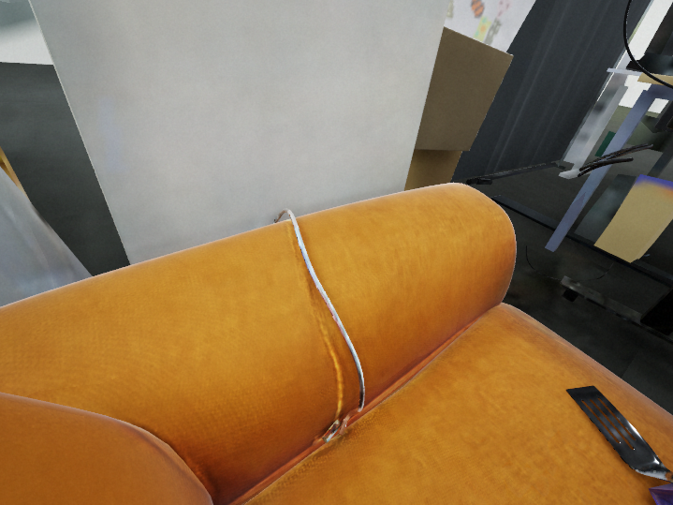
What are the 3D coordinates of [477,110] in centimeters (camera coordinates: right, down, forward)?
(53.4, -53.6, 112.7)

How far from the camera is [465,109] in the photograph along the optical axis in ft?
3.575

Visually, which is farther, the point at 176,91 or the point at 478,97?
the point at 478,97

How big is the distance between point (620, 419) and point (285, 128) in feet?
1.715

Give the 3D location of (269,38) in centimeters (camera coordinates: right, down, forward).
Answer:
(-7.0, -22.5, 32.1)

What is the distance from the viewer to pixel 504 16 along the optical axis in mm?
1001

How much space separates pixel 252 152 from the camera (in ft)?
1.230

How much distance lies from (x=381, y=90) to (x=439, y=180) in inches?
41.71

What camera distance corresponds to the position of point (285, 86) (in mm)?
356

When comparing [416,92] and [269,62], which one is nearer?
[269,62]

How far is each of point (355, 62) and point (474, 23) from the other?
34.24 inches

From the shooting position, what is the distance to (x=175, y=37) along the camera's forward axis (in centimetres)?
27.8

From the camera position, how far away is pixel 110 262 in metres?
1.127

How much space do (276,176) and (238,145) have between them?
66mm

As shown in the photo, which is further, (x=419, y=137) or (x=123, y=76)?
(x=419, y=137)

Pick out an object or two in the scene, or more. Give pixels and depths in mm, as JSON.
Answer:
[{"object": "cord", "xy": [335, 316], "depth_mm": 291}]

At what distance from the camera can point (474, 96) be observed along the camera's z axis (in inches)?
42.36

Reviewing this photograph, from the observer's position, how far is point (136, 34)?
0.863ft
